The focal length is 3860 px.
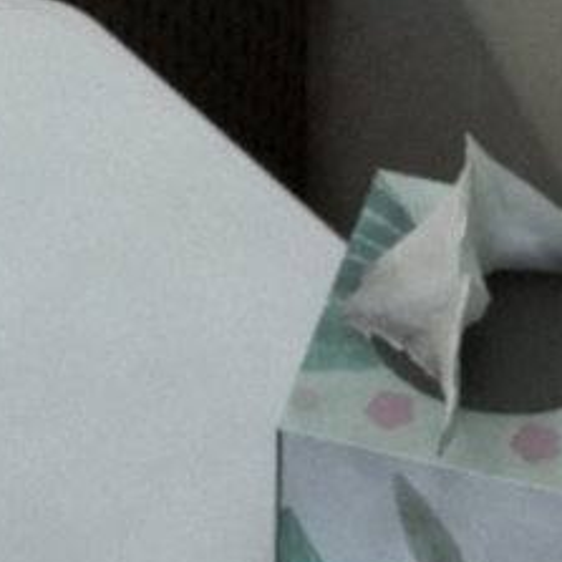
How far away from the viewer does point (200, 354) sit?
1352 millimetres

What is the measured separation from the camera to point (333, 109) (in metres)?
1.811

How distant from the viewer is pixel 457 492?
115.4 centimetres

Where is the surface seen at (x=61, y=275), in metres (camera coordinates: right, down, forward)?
(-0.078, -0.002, 1.376)

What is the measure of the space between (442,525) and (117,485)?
17.8 cm

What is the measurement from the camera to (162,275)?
54.19 inches

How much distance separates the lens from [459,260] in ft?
3.693

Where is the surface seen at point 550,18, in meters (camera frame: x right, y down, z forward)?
(0.113, -0.110, 1.618)

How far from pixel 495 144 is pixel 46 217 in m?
0.361

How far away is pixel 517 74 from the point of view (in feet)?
5.451

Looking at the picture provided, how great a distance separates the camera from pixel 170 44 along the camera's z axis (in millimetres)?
1698

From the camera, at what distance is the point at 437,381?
3.826ft

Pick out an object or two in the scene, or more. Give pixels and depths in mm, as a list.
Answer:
- tissue (396, 298): 1172 mm
